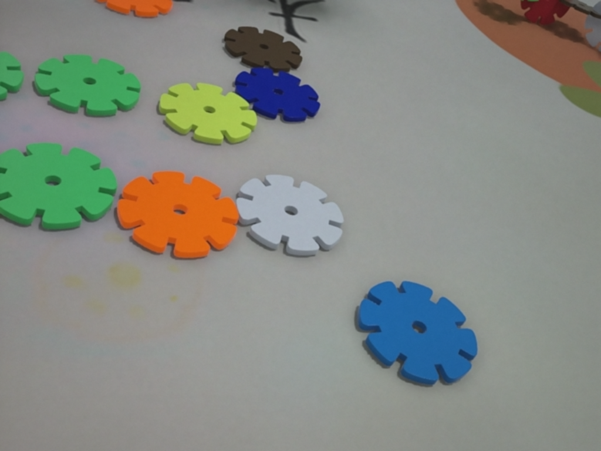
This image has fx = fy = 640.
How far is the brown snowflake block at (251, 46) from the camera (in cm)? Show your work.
Real size: about 3.3 cm
Opposite edges: (224, 41), (302, 57)
Size in pixels = sqrt((302 - 224)^2 + (57 - 41)^2) = 80 px
Depth = focal length * real size / size in pixels = 640 * 3.3 / 80 = 26.4 cm
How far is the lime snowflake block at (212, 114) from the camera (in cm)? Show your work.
Real size: about 3.3 cm
Opposite edges: (159, 101), (255, 125)
Size in pixels = sqrt((255 - 159)^2 + (125 - 101)^2) = 99 px
Depth = focal length * real size / size in pixels = 640 * 3.3 / 99 = 21.3 cm
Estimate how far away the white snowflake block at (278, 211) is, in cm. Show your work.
Real size: about 3.2 cm
Opposite edges: (237, 198), (342, 231)
Size in pixels = sqrt((342 - 237)^2 + (231 - 198)^2) = 110 px
Depth = focal length * real size / size in pixels = 640 * 3.2 / 110 = 18.6 cm
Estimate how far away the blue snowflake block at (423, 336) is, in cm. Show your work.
Real size: about 3.2 cm
Opposite edges: (364, 298), (471, 367)
Size in pixels = sqrt((471 - 364)^2 + (367 - 298)^2) = 127 px
Depth = focal length * real size / size in pixels = 640 * 3.2 / 127 = 16.1 cm
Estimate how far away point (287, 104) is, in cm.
23.6
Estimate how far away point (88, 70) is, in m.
0.216
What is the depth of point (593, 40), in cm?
39.6
